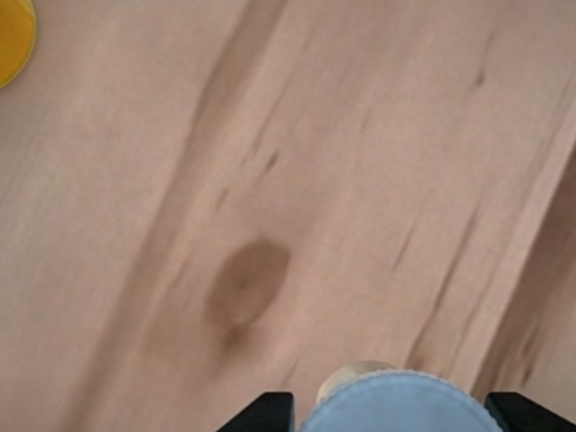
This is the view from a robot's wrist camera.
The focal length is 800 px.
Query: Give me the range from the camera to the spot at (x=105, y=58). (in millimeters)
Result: 223 millimeters
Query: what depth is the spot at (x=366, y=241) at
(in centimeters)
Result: 21.4 centimeters
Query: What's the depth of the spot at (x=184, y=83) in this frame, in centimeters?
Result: 22.1 centimeters
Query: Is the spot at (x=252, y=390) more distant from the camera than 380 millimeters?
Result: No
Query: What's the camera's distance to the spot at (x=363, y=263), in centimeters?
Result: 21.3 centimeters
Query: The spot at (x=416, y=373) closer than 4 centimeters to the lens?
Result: No
